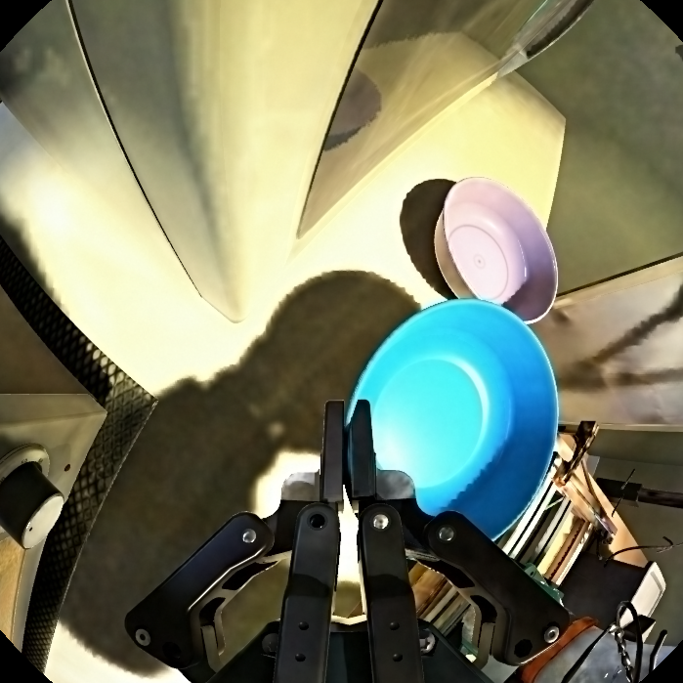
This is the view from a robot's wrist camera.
How long would a straight line from the spot at pixel (604, 222) to the spot at pixel (205, 304) be, in centimeters? Round it.

78

Give me the depth of the spot at pixel (573, 505). [centimeters] Round it.

38

Check: the pink bowl at pixel (485, 260) nearer than 50 centimeters to camera? Reply YES or NO.

YES

Distance of the spot at pixel (604, 222) from the lens, in centimeters? Round it.

48

between the spot at pixel (479, 328) and the spot at pixel (654, 252) which is further from camera

spot at pixel (654, 252)

